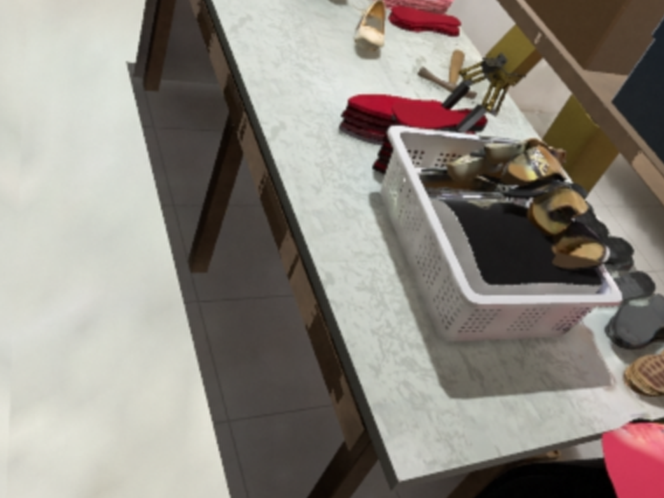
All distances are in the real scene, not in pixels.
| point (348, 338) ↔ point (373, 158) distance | 0.50m |
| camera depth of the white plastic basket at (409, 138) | 1.41m |
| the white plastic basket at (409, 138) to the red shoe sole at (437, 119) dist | 0.11m |
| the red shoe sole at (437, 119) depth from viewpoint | 1.48m |
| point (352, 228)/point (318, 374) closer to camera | point (352, 228) |
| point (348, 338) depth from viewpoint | 1.19m |
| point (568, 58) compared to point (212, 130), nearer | point (568, 58) |
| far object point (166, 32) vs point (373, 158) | point (166, 32) |
